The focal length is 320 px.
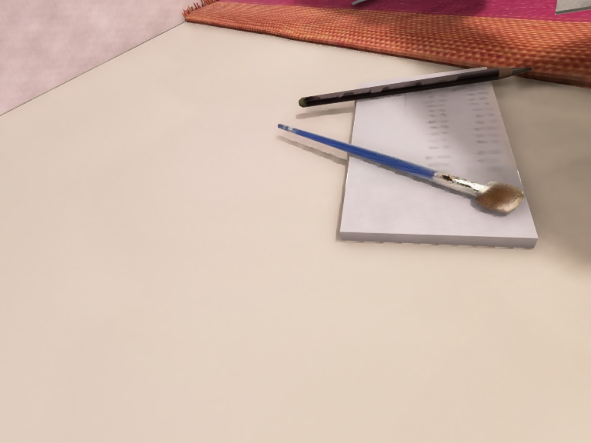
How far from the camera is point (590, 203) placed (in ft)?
0.56

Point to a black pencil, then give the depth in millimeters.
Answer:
(312,101), 287 millimeters

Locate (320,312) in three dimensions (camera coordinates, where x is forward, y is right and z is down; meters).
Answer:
(0.168, 0.013, 0.047)

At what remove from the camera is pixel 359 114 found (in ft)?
0.87

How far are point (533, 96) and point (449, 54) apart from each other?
8.9 cm

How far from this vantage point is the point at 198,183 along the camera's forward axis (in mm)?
273

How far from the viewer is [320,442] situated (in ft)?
0.43

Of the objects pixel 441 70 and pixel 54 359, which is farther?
pixel 441 70

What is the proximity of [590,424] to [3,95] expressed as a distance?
79.4 centimetres

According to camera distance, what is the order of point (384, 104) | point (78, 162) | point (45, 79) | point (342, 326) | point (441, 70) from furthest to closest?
point (45, 79), point (78, 162), point (441, 70), point (384, 104), point (342, 326)

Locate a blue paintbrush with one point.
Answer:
[494, 197]

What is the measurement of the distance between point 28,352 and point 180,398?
0.381 ft

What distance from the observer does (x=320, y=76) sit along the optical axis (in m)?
0.35

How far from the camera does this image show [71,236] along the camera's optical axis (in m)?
0.27

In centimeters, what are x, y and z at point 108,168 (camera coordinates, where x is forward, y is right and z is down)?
(33.0, -19.1, -5.4)

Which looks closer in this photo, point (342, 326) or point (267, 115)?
point (342, 326)

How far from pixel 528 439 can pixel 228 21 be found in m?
0.64

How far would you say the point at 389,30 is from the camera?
35.5 cm

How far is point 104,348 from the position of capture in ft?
0.61
